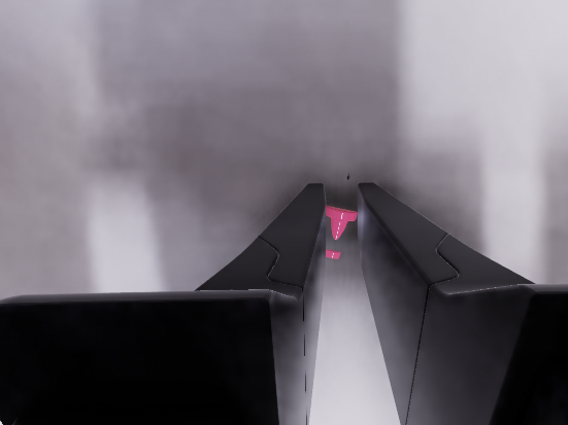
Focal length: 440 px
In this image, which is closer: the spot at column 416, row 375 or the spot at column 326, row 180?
spot at column 416, row 375

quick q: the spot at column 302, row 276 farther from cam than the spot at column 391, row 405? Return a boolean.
false

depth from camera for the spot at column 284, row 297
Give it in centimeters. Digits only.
4.7

